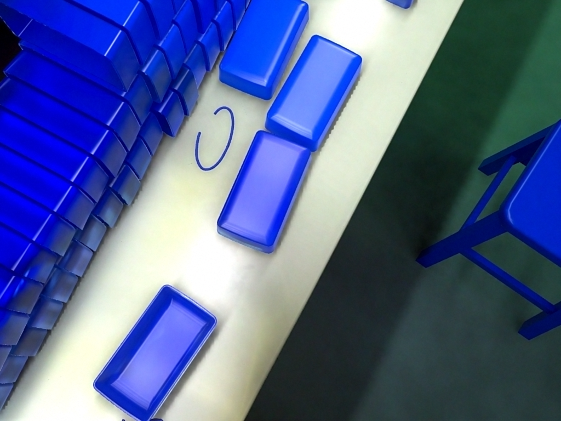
What is the depth value of the blue case @ (179,335)?
73.4 centimeters
What's the depth of the spot at pixel (3,8) in this frame?
61.5 centimeters
What's the distance from my viewpoint to the spot at pixel (306,397)?
145.0 centimeters
How far is the blue case @ (179,335) away from the spot at pixel (85,182)?
22.2 centimeters
What is the depth value of the spot at pixel (75,189)?
62.3 centimeters
Which of these is closer to the viewer: the spot at pixel (501,276) or the spot at pixel (85,182)?
the spot at pixel (85,182)
From the camera, how far is the spot at pixel (339,413)?
144.3 centimeters
